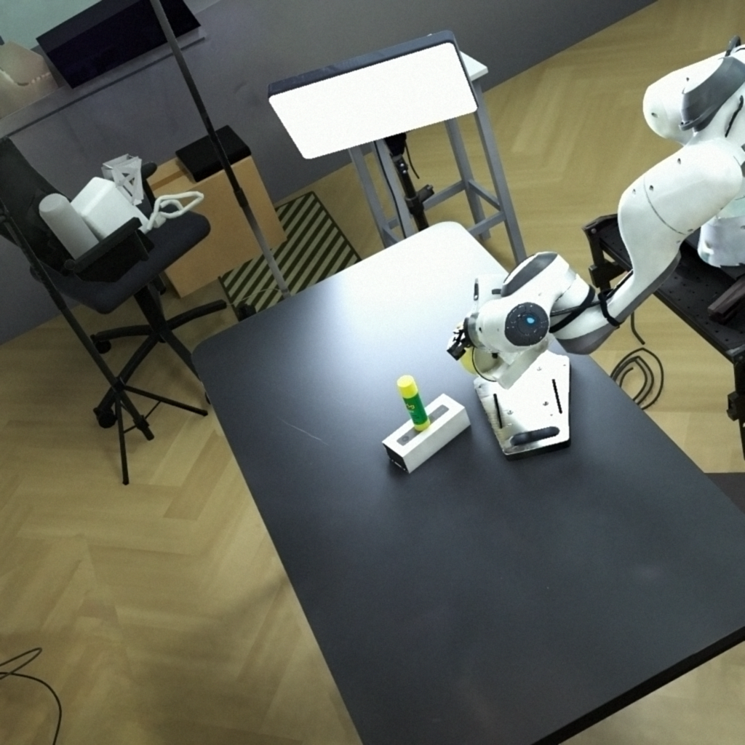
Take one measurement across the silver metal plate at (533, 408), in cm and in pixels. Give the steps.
Actual size: about 15.8 cm
Opposite edges: (490, 424), (571, 394)
Apparent size = sqrt((571 - 490)^2 + (424 - 394)^2) = 86 px
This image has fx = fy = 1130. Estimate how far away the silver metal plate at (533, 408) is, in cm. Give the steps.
Distance = focal length * actual size / apparent size = 1130 * 15.8 / 86 = 207.6 cm
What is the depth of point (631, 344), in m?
3.238
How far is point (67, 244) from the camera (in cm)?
333.4
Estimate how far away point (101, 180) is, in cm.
341.1
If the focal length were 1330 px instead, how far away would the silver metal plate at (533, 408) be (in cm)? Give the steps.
Distance = focal length * actual size / apparent size = 1330 * 15.8 / 86 = 244.3 cm
